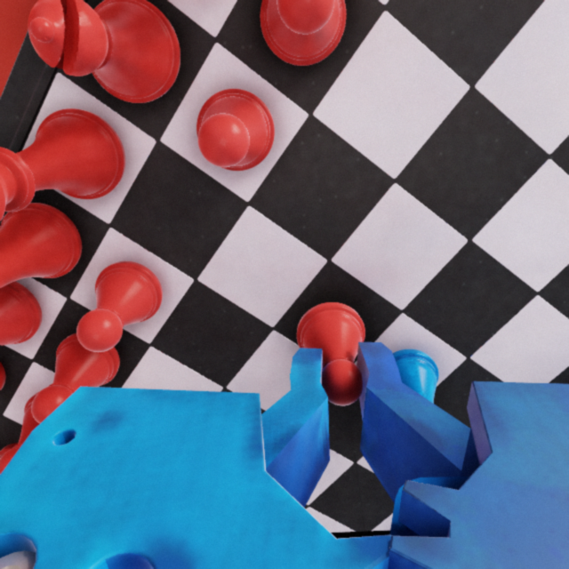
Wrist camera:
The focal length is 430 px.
Along the approach direction, how far must the gripper still advance to reach the red bishop at (140, 48)? Answer in millimetres. Just the number.
Answer: 8
Move the end effector until it points at the red bishop at (140, 48) — how far in each direction, sideways and vertical? Answer in millimetres.
Answer: left 22 and up 55
